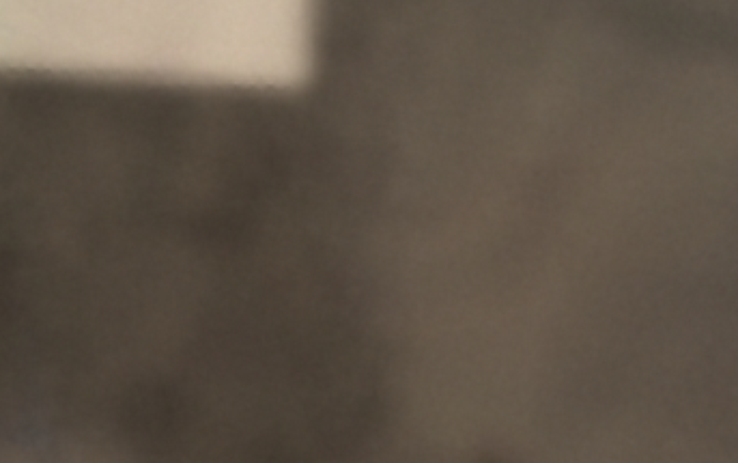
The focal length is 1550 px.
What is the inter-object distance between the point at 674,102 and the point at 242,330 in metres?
0.033

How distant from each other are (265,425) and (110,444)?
0.039 feet

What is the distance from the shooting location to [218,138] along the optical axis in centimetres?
9.2

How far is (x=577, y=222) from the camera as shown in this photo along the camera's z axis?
9.4 cm

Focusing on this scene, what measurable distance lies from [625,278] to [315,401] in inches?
0.96

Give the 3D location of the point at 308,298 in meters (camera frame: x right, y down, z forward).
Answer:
(-0.004, 0.004, 0.101)

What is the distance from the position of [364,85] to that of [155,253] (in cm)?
2.0

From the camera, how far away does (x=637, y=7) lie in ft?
0.274

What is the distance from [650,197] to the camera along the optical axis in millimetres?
92

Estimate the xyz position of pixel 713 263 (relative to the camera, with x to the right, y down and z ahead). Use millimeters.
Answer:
(21, 2, 96)

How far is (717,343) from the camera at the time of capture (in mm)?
101

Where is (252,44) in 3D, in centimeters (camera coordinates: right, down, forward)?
(-0.6, -1.0, 8.7)

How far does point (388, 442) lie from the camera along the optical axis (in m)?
0.110

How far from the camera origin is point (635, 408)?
0.106 meters

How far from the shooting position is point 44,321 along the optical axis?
0.343 feet

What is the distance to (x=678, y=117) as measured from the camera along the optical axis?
0.289ft

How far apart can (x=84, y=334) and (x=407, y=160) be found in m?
0.027
